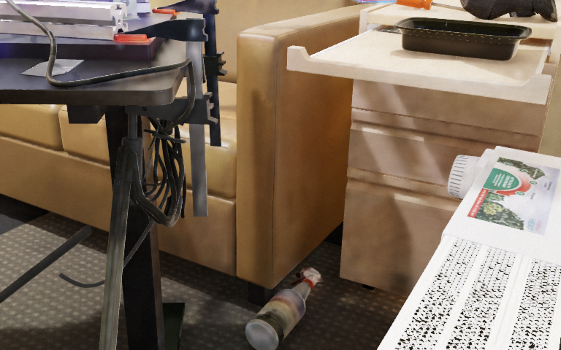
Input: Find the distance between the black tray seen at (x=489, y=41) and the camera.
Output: It's 2.9 ft away.
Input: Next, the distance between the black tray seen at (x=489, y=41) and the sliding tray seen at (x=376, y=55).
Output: That's roughly 0.6 ft.
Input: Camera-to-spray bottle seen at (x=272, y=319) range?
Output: The camera is 4.2 ft from the spray bottle seen at (x=272, y=319).
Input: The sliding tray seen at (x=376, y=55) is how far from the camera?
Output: The camera is 3.1 ft from the sliding tray seen at (x=376, y=55).
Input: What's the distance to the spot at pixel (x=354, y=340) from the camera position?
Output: Somewhere near 4.4 ft.
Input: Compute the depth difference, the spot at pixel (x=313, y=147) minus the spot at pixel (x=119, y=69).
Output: About 2.4 ft further away.
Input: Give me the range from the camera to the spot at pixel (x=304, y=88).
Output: The spot at pixel (x=304, y=88) sits about 4.0 ft away.
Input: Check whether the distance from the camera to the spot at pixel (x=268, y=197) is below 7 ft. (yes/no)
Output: yes
